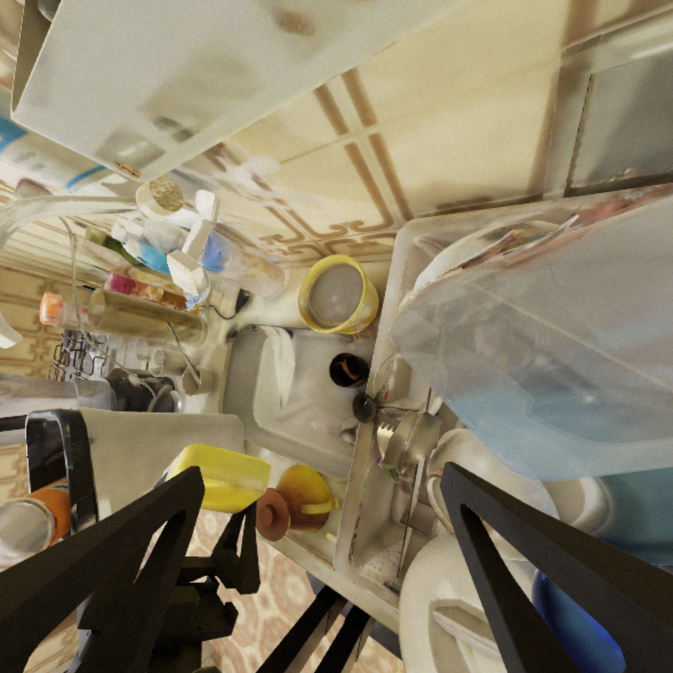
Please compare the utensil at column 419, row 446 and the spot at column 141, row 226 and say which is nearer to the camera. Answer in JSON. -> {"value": "utensil at column 419, row 446"}
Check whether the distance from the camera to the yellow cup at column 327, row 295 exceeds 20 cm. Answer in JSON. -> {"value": true}
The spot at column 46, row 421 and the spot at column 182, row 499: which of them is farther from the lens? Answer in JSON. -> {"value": "spot at column 46, row 421"}
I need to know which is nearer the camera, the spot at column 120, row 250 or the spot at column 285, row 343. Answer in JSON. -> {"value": "spot at column 120, row 250"}
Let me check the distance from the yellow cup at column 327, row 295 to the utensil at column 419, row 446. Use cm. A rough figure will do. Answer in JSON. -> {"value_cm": 26}
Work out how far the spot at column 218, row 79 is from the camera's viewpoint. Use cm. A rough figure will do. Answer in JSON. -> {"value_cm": 12}
